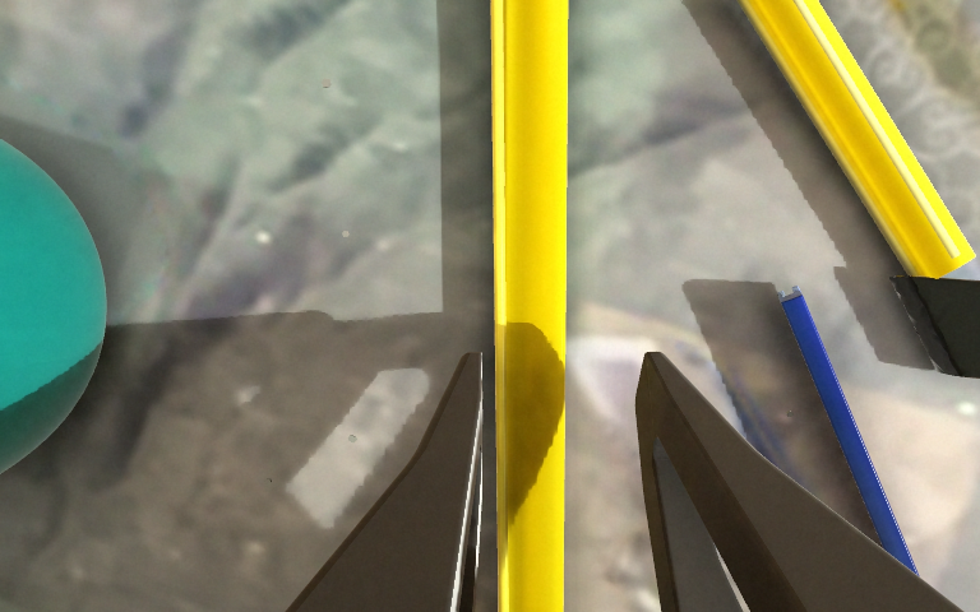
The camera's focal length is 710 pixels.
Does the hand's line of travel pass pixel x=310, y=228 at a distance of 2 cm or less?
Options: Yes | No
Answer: No
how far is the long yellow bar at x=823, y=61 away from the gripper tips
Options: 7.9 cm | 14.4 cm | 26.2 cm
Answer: 7.9 cm
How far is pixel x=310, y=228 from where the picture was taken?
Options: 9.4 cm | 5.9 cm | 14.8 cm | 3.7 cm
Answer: 14.8 cm
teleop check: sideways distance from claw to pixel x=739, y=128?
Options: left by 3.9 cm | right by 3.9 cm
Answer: right by 3.9 cm
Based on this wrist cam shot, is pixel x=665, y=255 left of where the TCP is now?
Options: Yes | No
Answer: No
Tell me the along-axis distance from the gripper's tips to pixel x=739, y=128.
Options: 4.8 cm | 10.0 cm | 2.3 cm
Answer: 4.8 cm
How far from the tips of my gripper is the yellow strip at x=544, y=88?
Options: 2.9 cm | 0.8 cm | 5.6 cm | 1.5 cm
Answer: 5.6 cm
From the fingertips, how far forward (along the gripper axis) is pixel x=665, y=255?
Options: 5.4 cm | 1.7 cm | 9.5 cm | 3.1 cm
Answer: 3.1 cm
